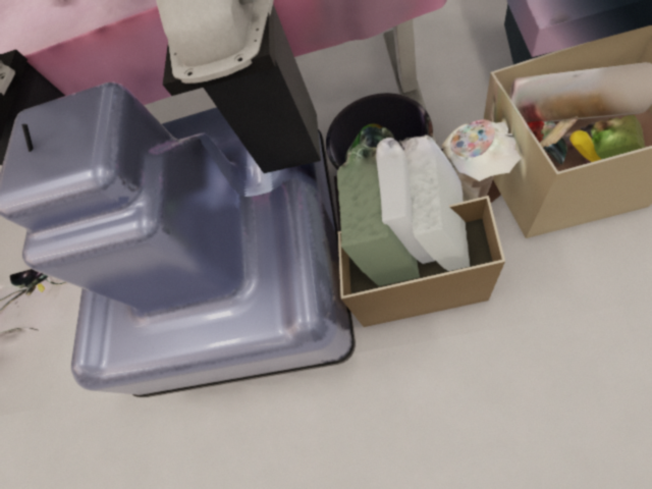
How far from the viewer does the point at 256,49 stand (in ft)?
1.87

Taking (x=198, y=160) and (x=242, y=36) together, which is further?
(x=198, y=160)

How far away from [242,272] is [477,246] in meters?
0.55

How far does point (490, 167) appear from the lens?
93.7 centimetres

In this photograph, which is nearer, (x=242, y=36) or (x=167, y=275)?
(x=242, y=36)

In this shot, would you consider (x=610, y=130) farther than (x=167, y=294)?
Yes

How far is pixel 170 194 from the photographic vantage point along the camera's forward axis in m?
0.65

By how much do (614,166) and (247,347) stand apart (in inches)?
33.68

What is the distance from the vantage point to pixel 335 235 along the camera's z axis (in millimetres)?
1070

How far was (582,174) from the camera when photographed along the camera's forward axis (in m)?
0.85

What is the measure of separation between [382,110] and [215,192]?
22.08 inches

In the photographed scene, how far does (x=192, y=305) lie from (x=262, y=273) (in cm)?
16.3

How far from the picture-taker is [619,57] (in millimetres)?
997

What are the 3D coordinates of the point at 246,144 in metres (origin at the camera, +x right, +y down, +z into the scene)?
(-0.168, -0.211, 0.839)

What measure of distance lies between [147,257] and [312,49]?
0.54m

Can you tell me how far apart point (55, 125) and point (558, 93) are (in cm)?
101.9

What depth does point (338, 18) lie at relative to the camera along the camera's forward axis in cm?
78.4

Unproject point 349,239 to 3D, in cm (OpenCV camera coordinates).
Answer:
(5.1, -1.0, 84.9)

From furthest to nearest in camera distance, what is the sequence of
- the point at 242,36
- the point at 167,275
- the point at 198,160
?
the point at 198,160, the point at 167,275, the point at 242,36

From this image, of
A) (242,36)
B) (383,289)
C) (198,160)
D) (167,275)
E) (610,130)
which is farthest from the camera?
(610,130)

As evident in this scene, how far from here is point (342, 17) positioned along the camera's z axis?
0.78 meters

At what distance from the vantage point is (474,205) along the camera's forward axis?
89.8 centimetres

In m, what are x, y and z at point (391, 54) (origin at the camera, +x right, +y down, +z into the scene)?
(0.244, -0.706, 1.479)
